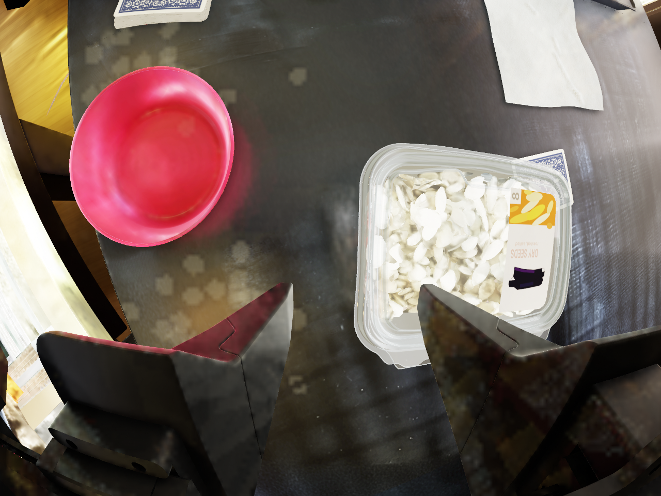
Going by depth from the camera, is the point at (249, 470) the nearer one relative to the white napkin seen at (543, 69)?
yes

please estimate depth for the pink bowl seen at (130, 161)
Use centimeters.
21.6 centimeters

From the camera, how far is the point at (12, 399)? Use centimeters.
17.3 centimeters

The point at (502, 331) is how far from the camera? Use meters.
0.068 meters

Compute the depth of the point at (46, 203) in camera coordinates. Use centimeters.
27.2 centimeters

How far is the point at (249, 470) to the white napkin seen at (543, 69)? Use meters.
0.413 meters

